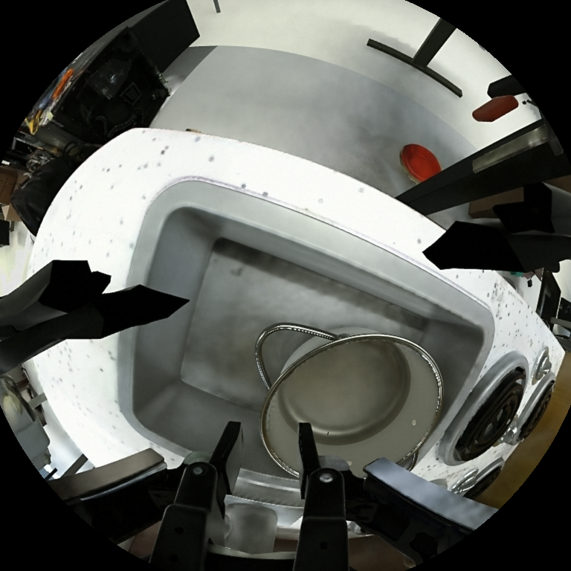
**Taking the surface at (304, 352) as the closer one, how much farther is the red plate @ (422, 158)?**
Just about 470 millimeters.

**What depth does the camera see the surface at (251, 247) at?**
The depth is 163 millimeters.

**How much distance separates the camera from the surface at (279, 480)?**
The surface at (279, 480) sits about 114 millimeters away.

